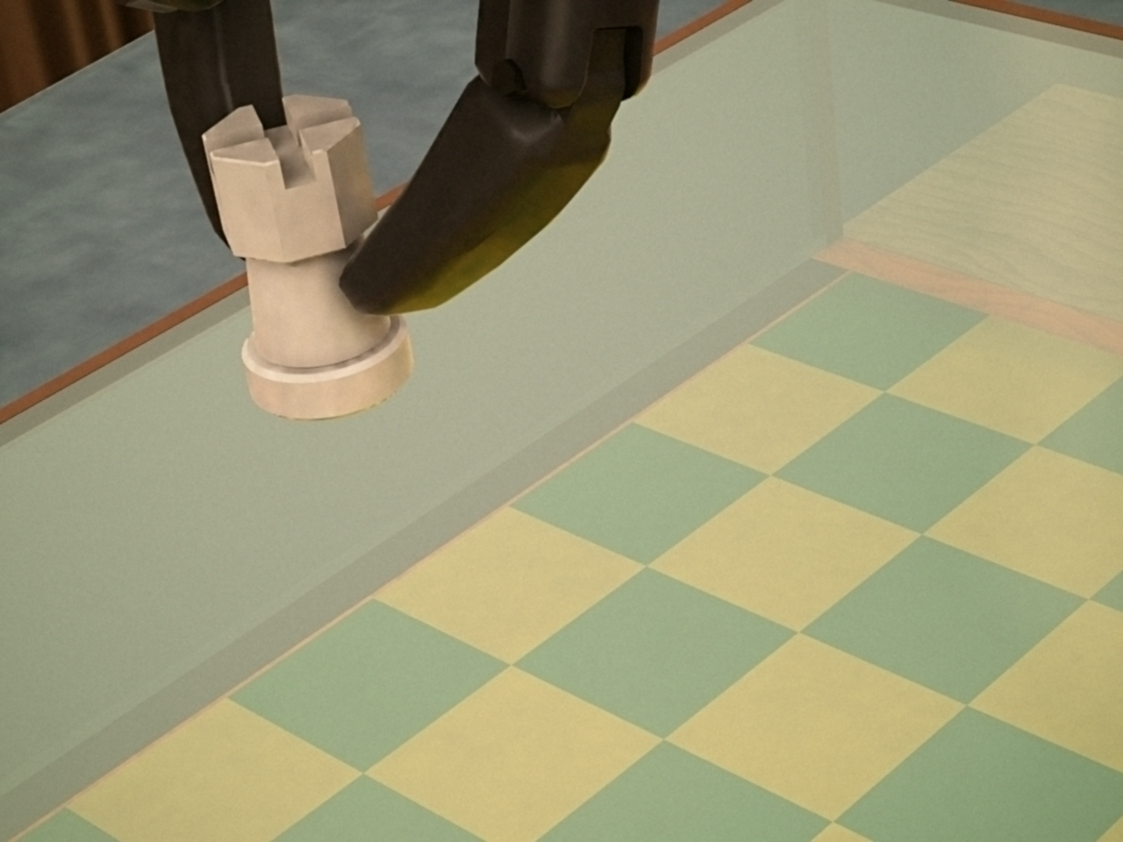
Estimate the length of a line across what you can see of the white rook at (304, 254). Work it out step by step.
True size ≈ 3.8 cm
Edge pixels: (276, 127), (341, 417)
Size in pixels = √((341 − 276)² + (417 − 127)²) = 297 px
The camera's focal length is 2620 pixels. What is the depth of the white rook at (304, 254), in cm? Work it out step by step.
Depth = focal length × true size / size in pixels = 2620 × 3.8 / 297 = 33.5 cm
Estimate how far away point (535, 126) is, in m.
0.30
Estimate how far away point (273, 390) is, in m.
0.34
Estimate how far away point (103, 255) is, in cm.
69.0
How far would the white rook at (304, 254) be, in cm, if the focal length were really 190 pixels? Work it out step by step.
Depth = focal length × true size / size in pixels = 190 × 3.8 / 297 = 2.4 cm
